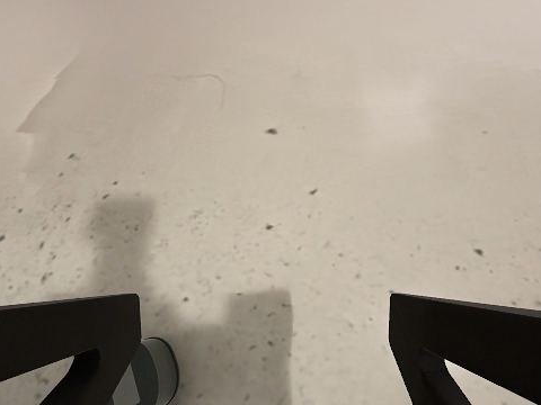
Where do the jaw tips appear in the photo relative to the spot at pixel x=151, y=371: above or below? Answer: above
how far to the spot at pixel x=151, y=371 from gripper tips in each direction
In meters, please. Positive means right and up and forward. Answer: -0.052, -0.045, 0.035
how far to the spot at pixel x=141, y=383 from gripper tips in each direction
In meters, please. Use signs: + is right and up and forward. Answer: -0.056, -0.049, 0.033
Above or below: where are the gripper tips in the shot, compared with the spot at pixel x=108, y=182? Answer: below
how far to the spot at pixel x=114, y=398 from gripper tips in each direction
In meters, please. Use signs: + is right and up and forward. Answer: -0.066, -0.054, 0.031
